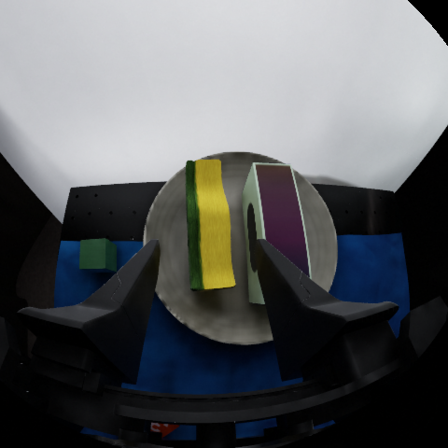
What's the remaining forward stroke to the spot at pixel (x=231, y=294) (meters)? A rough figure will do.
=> 0.03 metres
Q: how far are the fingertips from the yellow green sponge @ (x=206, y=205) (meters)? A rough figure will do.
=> 0.04 metres
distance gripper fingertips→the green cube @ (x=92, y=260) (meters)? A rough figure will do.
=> 0.13 metres
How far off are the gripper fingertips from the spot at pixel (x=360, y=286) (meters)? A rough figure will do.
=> 0.22 metres
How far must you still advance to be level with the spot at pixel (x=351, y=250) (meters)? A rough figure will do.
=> 0.07 metres
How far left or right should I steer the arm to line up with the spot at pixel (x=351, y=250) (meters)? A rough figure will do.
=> 0.18 metres right
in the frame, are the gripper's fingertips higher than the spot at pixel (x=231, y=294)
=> yes
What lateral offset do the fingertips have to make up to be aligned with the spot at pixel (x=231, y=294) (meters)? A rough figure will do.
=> 0.03 metres right
